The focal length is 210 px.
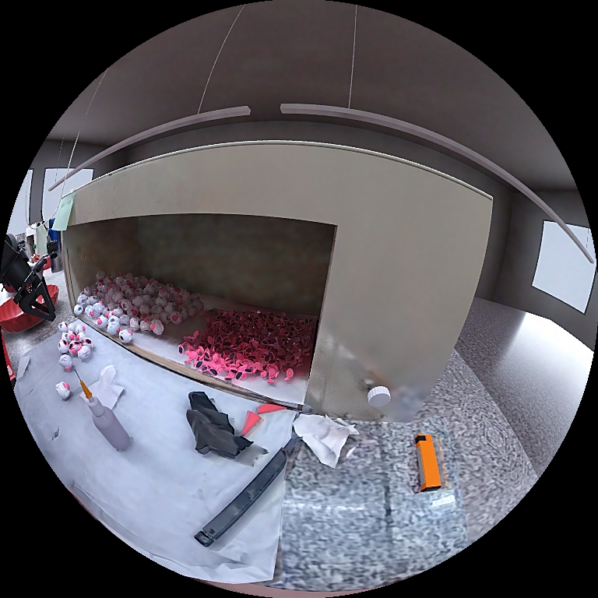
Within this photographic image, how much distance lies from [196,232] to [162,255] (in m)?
0.139

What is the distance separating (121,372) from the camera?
0.211 m

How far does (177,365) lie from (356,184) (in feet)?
1.005

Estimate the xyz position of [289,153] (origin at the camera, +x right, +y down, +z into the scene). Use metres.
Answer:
(-0.008, -0.119, 0.141)

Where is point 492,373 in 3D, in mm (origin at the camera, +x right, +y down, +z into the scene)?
(448, 172, 306)

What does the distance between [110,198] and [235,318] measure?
0.964ft

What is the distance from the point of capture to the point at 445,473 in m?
0.133

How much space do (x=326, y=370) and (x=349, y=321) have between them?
59 mm

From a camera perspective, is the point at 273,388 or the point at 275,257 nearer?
the point at 273,388

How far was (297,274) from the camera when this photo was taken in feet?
1.425

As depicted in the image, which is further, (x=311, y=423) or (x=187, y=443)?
(x=311, y=423)

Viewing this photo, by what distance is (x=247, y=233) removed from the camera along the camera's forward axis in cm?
41.9

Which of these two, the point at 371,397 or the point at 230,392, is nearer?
the point at 371,397

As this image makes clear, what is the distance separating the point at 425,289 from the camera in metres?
0.160

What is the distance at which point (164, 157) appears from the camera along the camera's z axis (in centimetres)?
15.1

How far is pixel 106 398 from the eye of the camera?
0.526 feet

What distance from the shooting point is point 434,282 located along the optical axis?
15.6cm
